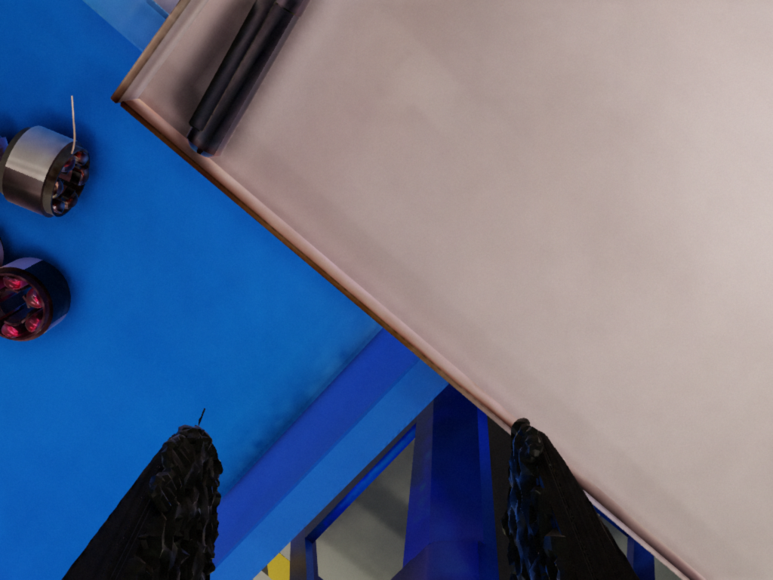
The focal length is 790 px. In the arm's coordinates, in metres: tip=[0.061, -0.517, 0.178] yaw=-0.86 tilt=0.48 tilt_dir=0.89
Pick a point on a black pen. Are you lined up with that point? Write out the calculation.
Black pen: at (209, 119)
Going straight down, the gripper lands at: (411, 249)
Error right in the image ≈ -0.055 m
Error up in the image ≈ 0.038 m
Image right, in the arm's axes = (cos(yaw), sin(yaw)) = (cos(-0.86), sin(-0.86)) = (0.652, -0.758)
Image up, in the arm's axes = (-sin(yaw), cos(yaw)) = (0.758, 0.652)
Move = error right × image right + error up × image up = -0.055 × (0.652, -0.758) + 0.038 × (0.758, 0.652) = (-0.007, 0.066) m
New position = tip + move = (0.061, -0.517) + (-0.007, 0.066) = (0.054, -0.451) m
Distance to move = √((-0.007)² + 0.066²) = 0.066 m
Lined up (within 0.02 m)? 0.066 ≥ 0.02, so no
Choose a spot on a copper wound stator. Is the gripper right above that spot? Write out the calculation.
Copper wound stator: at (41, 157)
Going straight down, the gripper lands at: (411, 249)
Error right in the image ≈ -0.160 m
Error up in the image ≈ 0.014 m
Image right, in the arm's axes = (cos(yaw), sin(yaw)) = (cos(-0.86), sin(-0.86)) = (0.652, -0.758)
Image up, in the arm's axes = (-sin(yaw), cos(yaw)) = (0.758, 0.652)
Move = error right × image right + error up × image up = -0.160 × (0.652, -0.758) + 0.014 × (0.758, 0.652) = (-0.094, 0.130) m
New position = tip + move = (0.061, -0.517) + (-0.094, 0.130) = (-0.033, -0.387) m
Distance to move = √((-0.094)² + 0.130²) = 0.160 m
Lined up (within 0.02 m)? 0.160 ≥ 0.02, so no
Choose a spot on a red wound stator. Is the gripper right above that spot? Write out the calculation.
Red wound stator: at (36, 322)
Going straight down, the gripper lands at: (411, 249)
Error right in the image ≈ -0.176 m
Error up in the image ≈ -0.062 m
Image right, in the arm's axes = (cos(yaw), sin(yaw)) = (cos(-0.86), sin(-0.86)) = (0.652, -0.758)
Image up, in the arm's axes = (-sin(yaw), cos(yaw)) = (0.758, 0.652)
Move = error right × image right + error up × image up = -0.176 × (0.652, -0.758) + (-0.062) × (0.758, 0.652) = (-0.162, 0.093) m
New position = tip + move = (0.061, -0.517) + (-0.162, 0.093) = (-0.101, -0.424) m
Distance to move = √((-0.162)² + 0.093²) = 0.187 m
Lined up (within 0.02 m)? 0.187 ≥ 0.02, so no
